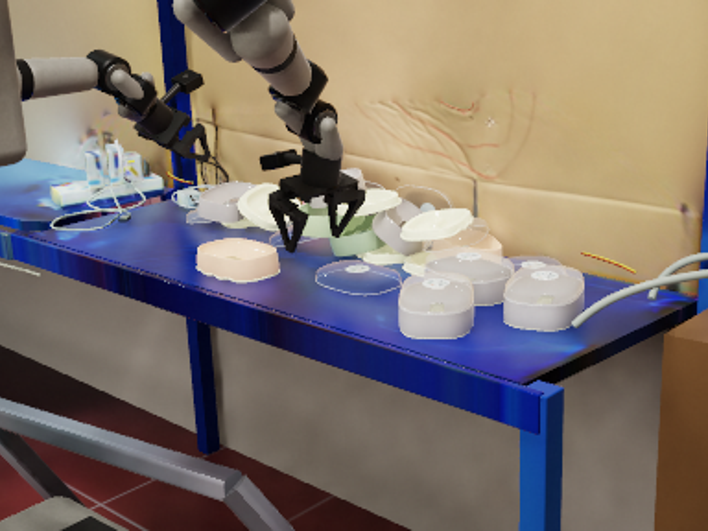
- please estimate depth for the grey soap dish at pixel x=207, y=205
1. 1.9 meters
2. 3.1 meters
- 1
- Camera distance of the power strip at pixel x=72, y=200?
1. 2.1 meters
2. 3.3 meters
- 1
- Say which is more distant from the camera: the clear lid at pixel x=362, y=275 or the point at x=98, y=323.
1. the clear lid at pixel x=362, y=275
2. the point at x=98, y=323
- 2
